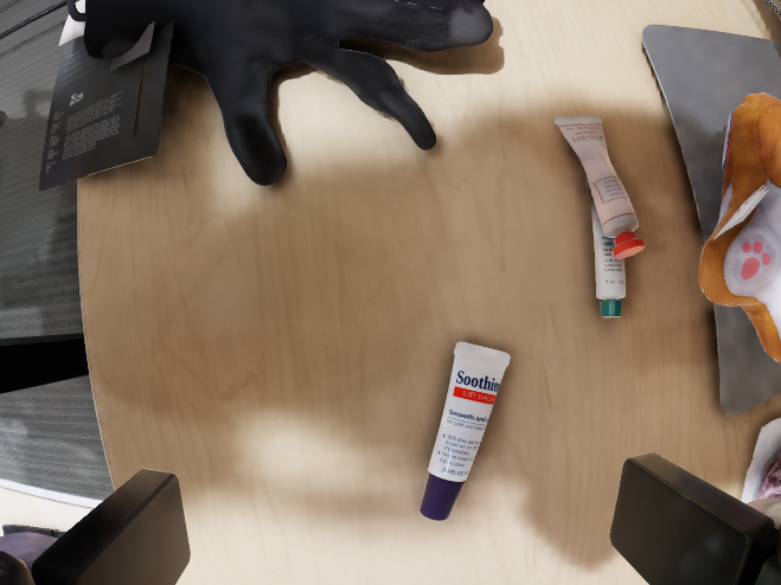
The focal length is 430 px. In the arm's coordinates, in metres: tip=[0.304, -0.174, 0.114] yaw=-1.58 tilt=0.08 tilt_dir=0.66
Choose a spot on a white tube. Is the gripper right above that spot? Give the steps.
White tube: at (475, 360)
Going straight down, the gripper lands at: (391, 392)
Error right in the image ≈ 0.039 m
Error up in the image ≈ 0.014 m
Image right, in the arm's axes = (cos(yaw), sin(yaw)) = (cos(-1.58), sin(-1.58)) = (-0.009, -1.000)
Image up, in the arm's axes = (-sin(yaw), cos(yaw)) = (1.000, -0.009)
Move = error right × image right + error up × image up = 0.039 × (-0.009, -1.000) + 0.014 × (1.000, -0.009) = (0.014, -0.039) m
New position = tip + move = (0.304, -0.174) + (0.014, -0.039) = (0.318, -0.213) m
Distance to move = √(0.014² + (-0.039)²) = 0.041 m
Lined up (within 0.02 m)? 0.041 ≥ 0.02, so no
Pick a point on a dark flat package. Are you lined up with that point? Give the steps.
Dark flat package: at (88, 94)
Going straight down, the gripper lands at: (391, 392)
Error right in the image ≈ -0.183 m
Error up in the image ≈ 0.164 m
Image right, in the arm's axes = (cos(yaw), sin(yaw)) = (cos(-1.58), sin(-1.58)) = (-0.009, -1.000)
Image up, in the arm's axes = (-sin(yaw), cos(yaw)) = (1.000, -0.009)
Move = error right × image right + error up × image up = -0.183 × (-0.009, -1.000) + 0.164 × (1.000, -0.009) = (0.166, 0.182) m
New position = tip + move = (0.304, -0.174) + (0.166, 0.182) = (0.470, 0.008) m
Distance to move = √(0.166² + 0.182²) = 0.246 m
Lined up (within 0.02 m)? 0.246 ≥ 0.02, so no
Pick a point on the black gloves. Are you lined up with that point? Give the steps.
Black gloves: at (228, 13)
Going straight down, the gripper lands at: (391, 392)
Error right in the image ≈ -0.081 m
Error up in the image ≈ 0.187 m
Image right, in the arm's axes = (cos(yaw), sin(yaw)) = (cos(-1.58), sin(-1.58)) = (-0.009, -1.000)
Image up, in the arm's axes = (-sin(yaw), cos(yaw)) = (1.000, -0.009)
Move = error right × image right + error up × image up = -0.081 × (-0.009, -1.000) + 0.187 × (1.000, -0.009) = (0.188, 0.079) m
New position = tip + move = (0.304, -0.174) + (0.188, 0.079) = (0.492, -0.095) m
Distance to move = √(0.188² + 0.079²) = 0.204 m
Lined up (within 0.02 m)? 0.204 ≥ 0.02, so no
